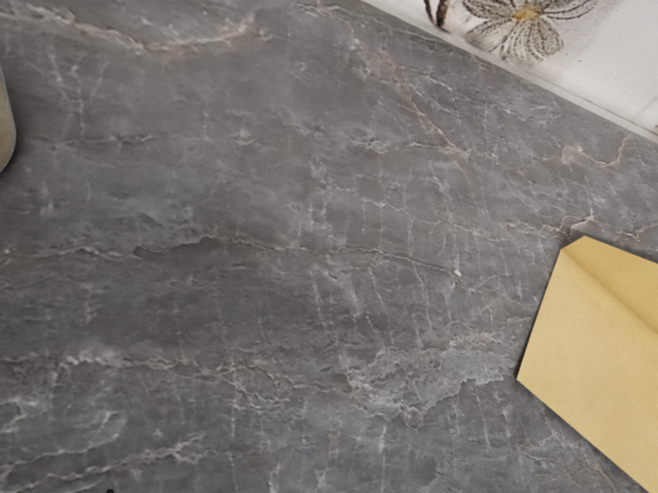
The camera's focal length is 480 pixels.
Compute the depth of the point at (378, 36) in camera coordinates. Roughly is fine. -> Approximately 35 cm
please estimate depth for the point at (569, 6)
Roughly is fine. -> Approximately 40 cm
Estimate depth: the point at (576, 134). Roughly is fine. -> Approximately 40 cm
